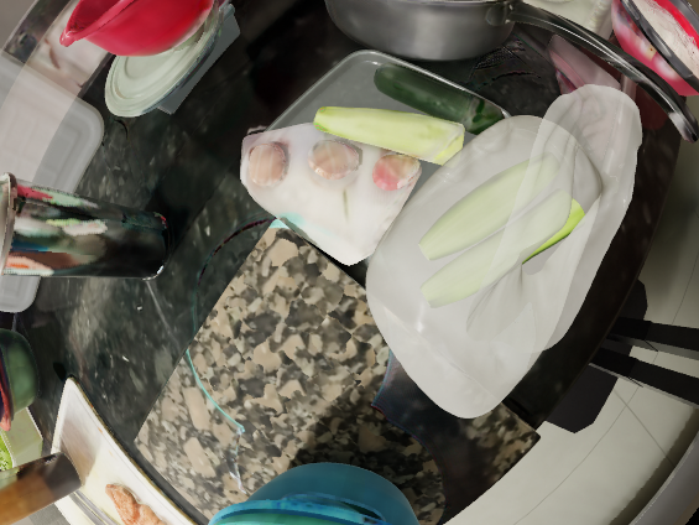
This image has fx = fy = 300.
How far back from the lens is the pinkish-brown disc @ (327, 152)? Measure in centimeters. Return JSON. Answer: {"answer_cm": 23.9}
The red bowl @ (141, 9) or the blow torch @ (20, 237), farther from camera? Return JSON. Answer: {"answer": "red bowl"}
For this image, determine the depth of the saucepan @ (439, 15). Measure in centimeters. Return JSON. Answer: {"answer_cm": 17.8}
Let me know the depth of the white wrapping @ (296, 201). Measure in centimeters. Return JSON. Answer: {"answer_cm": 24.0}
